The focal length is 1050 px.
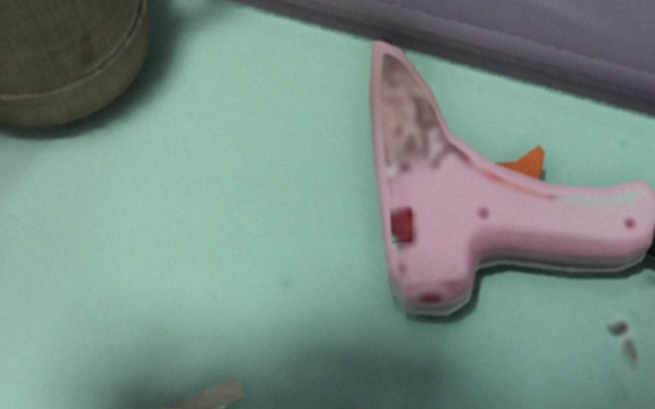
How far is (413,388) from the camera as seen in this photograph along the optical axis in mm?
393

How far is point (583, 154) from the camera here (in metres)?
0.44

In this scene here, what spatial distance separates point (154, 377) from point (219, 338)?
28mm

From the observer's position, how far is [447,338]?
40.1 centimetres

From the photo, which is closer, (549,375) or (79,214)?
(549,375)

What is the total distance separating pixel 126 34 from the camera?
432mm

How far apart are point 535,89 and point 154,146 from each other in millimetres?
164

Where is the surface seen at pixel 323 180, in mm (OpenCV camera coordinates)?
(-1, -10, 436)

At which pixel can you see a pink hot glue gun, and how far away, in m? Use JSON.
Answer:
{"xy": [456, 234], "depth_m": 0.393}

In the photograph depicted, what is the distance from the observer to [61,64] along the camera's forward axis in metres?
0.41

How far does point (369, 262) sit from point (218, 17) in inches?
5.38

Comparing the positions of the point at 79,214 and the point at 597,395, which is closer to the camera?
the point at 597,395

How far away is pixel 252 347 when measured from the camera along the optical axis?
1.322ft

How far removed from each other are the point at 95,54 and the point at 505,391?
0.673ft

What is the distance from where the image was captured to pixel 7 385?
399 millimetres

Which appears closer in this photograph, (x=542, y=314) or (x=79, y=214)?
(x=542, y=314)

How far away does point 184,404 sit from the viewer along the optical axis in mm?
391

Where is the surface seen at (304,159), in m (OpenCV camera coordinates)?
(-0.009, -0.019, 0.441)
